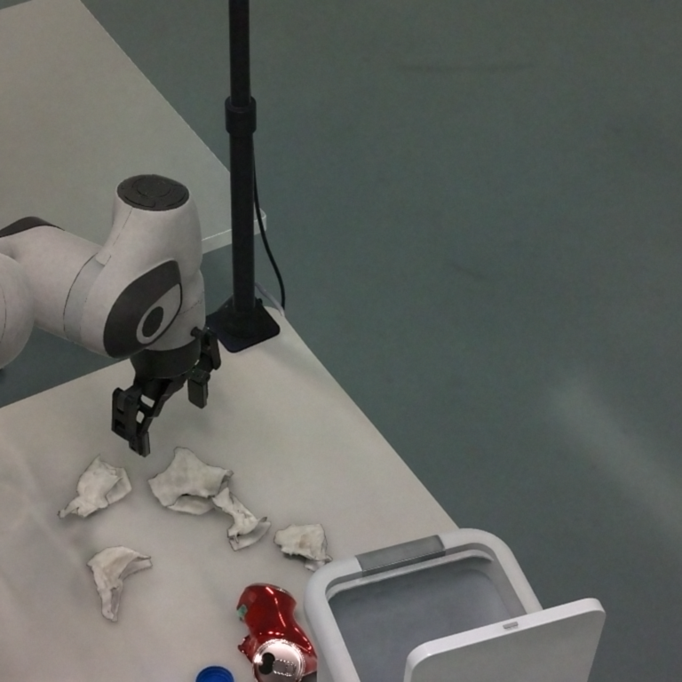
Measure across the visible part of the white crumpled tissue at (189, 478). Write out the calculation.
True size ≈ 6.8 cm
Edges: (173, 510), (199, 459)
Size in the image = √((199 - 173)² + (510 - 459)²) = 57 px
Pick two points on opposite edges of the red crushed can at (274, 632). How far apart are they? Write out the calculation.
True size ≈ 7.0 cm
Edges: (237, 647), (298, 623)
Size in the image = √((298 - 237)² + (647 - 623)²) = 66 px
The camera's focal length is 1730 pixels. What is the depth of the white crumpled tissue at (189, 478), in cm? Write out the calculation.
Depth = focal length × true size / size in the image = 1730 × 6.8 / 57 = 206.4 cm
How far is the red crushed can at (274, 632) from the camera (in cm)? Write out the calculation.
Depth = focal length × true size / size in the image = 1730 × 7.0 / 66 = 183.5 cm
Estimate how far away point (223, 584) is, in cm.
187.2
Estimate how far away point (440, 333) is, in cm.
322.2
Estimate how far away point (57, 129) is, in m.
2.418
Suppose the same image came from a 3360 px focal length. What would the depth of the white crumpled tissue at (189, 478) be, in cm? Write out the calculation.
Depth = focal length × true size / size in the image = 3360 × 6.8 / 57 = 400.8 cm
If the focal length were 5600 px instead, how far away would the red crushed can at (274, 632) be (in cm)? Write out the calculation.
Depth = focal length × true size / size in the image = 5600 × 7.0 / 66 = 593.9 cm
